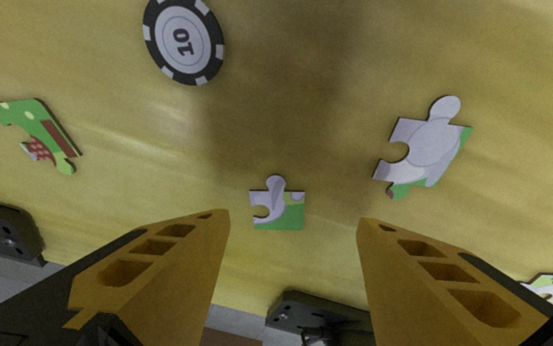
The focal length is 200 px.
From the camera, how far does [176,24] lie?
9.5cm

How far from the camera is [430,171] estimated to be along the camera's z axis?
0.415ft

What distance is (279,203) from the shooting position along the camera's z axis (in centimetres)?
15.2

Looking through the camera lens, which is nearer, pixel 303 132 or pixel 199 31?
pixel 199 31

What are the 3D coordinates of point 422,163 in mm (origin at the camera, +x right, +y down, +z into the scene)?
(90, -6, 124)

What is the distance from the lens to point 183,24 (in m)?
0.095

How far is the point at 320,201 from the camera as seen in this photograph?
0.151 m

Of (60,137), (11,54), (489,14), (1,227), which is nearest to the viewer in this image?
(489,14)

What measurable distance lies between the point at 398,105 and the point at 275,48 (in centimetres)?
7.3

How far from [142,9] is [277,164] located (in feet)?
0.348

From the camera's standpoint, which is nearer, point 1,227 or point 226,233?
point 226,233

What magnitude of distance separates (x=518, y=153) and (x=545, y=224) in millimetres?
75

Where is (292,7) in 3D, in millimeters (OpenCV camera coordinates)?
(7, -75, 91)

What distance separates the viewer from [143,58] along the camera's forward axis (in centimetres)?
10.8

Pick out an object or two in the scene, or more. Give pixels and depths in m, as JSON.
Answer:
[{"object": "round chip", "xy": [177, 51], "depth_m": 0.102}]

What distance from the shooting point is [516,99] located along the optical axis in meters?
0.103

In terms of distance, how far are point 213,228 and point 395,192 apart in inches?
4.74

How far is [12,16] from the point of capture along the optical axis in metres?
0.103
